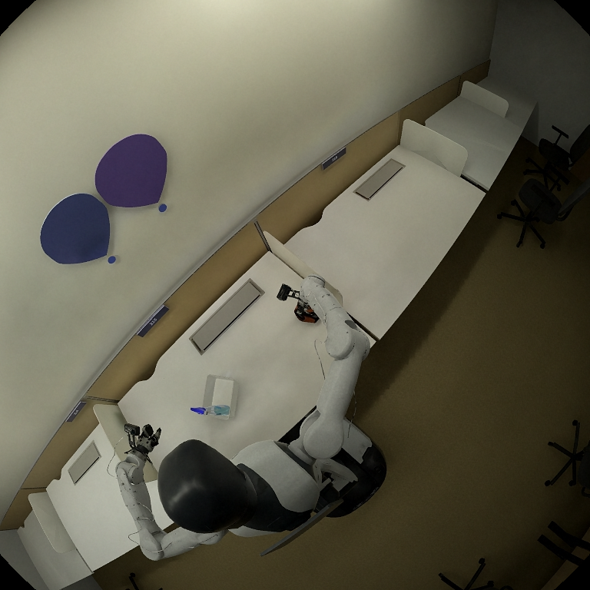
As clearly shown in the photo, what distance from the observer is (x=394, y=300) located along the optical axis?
138.8 centimetres

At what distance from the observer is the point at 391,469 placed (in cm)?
159.5

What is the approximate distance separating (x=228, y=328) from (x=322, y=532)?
5.569ft

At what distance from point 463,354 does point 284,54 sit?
2.243m

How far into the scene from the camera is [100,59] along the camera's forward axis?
416 mm

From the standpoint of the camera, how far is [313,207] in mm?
1674

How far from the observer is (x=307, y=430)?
0.682 meters

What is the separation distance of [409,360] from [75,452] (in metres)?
2.616

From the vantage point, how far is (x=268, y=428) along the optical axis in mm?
1192

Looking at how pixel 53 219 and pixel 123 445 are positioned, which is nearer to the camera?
pixel 53 219

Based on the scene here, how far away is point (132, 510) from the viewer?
631 millimetres

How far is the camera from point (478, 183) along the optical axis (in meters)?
1.540

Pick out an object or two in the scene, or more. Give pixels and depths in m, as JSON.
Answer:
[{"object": "translucent plastic tray", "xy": [215, 394], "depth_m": 1.298}]

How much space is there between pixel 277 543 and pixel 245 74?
1.566 m

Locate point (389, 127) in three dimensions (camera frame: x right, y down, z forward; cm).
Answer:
(68.9, -122.9, 163.6)

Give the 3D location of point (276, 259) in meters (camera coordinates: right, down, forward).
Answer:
(-0.109, -0.206, 1.550)

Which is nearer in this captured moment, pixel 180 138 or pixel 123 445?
pixel 180 138

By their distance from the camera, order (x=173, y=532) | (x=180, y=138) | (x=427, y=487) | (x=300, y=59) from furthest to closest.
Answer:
(x=427, y=487)
(x=300, y=59)
(x=180, y=138)
(x=173, y=532)
